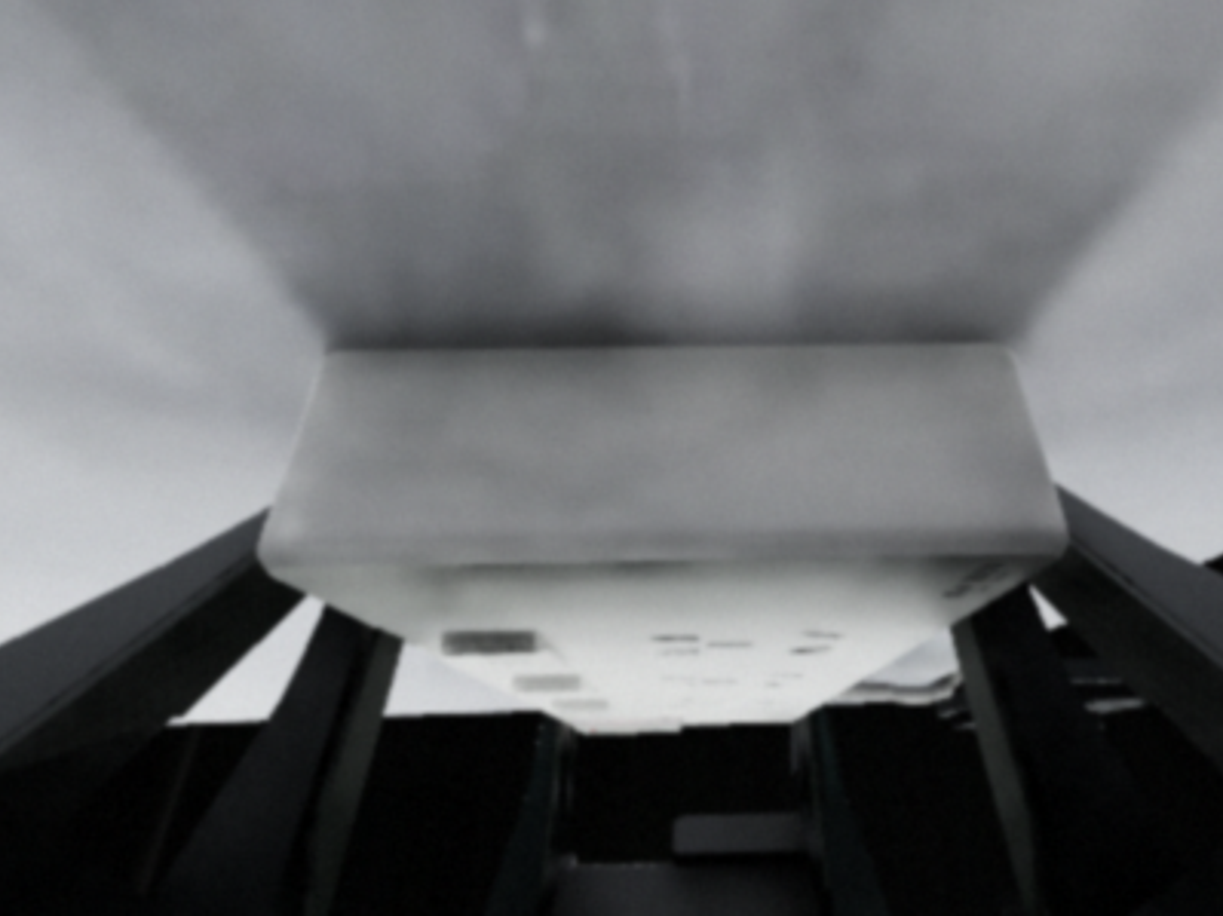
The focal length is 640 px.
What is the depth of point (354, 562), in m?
0.064
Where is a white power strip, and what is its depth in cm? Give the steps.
Location: (442, 464)
Edges: (258, 543), (1069, 533)
Apparent size = √((1069 − 258)² + (543 − 533)²) = 811 px
Physical size ≈ 8.2 cm
Distance = focal length × physical size / apparent size = 640 × 8.2 / 811 = 6.5 cm
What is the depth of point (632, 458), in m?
0.069
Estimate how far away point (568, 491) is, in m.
0.067
